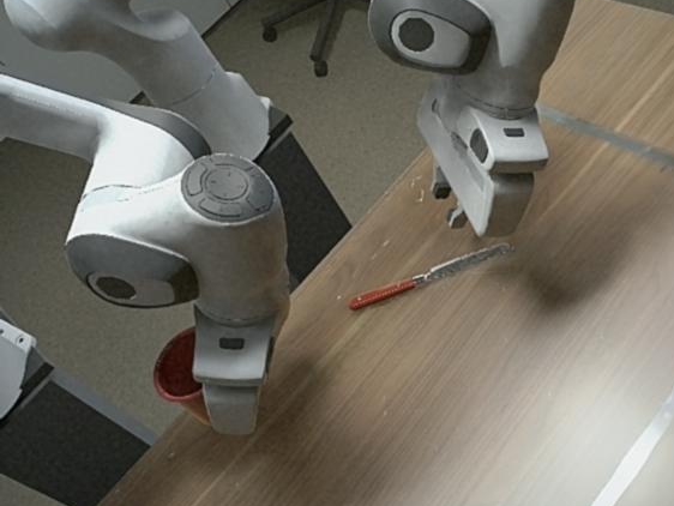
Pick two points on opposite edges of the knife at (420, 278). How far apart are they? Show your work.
Real size ≈ 21.0 cm
Endpoints: (349, 306), (512, 244)
Apparent size = √((512 - 349)² + (306 - 244)²) = 174 px
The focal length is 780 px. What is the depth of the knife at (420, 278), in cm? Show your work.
Distance = focal length × real size / apparent size = 780 × 21.0 / 174 = 94.1 cm
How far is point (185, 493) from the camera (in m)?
0.90
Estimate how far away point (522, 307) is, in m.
0.88
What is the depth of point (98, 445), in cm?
119.6
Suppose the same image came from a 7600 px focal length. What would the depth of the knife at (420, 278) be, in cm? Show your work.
Distance = focal length × real size / apparent size = 7600 × 21.0 / 174 = 917.2 cm
